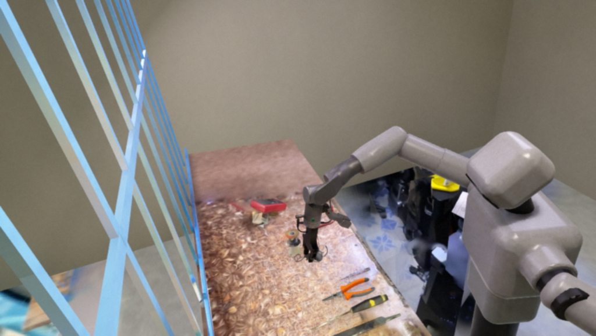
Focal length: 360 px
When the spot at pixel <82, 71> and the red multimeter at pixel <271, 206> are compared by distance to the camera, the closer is the spot at pixel <82, 71>.
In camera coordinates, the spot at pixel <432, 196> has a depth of 88.9 in.
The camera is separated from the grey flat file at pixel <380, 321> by 43.9 in.
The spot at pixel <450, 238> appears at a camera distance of 80.0 in.
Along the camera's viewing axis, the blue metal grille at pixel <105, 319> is 16.3 in out.
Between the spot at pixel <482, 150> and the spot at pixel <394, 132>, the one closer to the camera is the spot at pixel <482, 150>.
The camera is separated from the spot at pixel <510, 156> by 32.1 in.
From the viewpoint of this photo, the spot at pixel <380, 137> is 46.3 in away.
